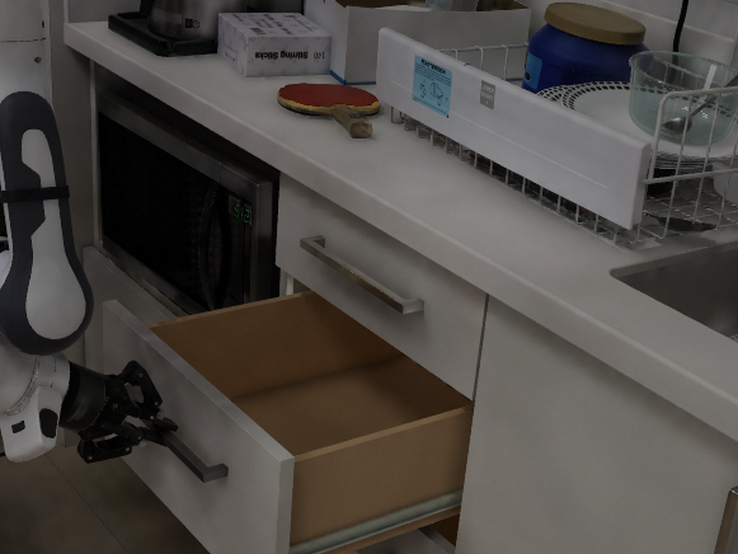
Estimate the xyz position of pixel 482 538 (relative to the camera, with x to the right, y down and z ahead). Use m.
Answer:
(0.139, 0.320, 1.537)

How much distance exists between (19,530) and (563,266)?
133.9 centimetres

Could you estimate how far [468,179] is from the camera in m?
1.645

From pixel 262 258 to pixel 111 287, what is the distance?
1.817 feet

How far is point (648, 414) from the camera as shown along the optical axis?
127.2 cm

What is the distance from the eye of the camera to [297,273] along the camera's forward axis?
5.883 feet

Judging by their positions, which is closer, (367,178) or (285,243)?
(367,178)

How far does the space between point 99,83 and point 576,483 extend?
1.309 metres

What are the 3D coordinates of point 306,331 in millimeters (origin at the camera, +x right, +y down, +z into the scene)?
(-91, 80, 1866)

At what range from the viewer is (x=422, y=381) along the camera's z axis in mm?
1928

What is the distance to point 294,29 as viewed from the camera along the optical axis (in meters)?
2.058

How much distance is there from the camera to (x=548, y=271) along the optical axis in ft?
4.536

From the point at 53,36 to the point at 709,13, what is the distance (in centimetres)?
111.4

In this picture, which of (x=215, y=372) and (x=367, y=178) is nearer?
(x=367, y=178)

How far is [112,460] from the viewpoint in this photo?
8.380 feet

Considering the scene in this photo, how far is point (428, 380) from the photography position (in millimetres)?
1934

